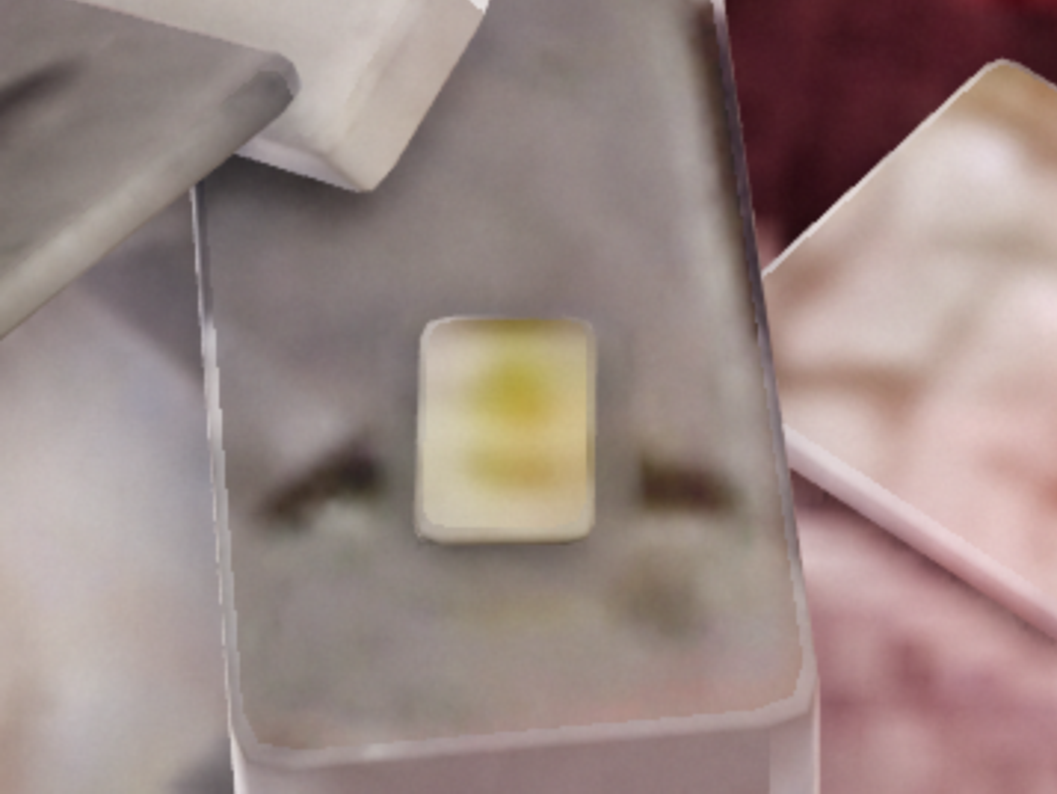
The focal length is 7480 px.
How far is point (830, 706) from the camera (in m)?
1.16
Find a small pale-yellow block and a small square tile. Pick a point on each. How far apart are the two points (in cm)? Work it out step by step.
Small pale-yellow block: pixel (531, 425), depth ≈ 108.5 cm
Small square tile: pixel (1031, 336), depth ≈ 119.6 cm
Difference across the image ≈ 7.2 cm
Depth difference = 119.6 − 108.5 = 11.1 cm
Total distance = √(difference across the image² + depth difference²) = √(7.2² + 11.1²) = 13.2 cm
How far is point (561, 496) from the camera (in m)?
1.08
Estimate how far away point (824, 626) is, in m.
1.17
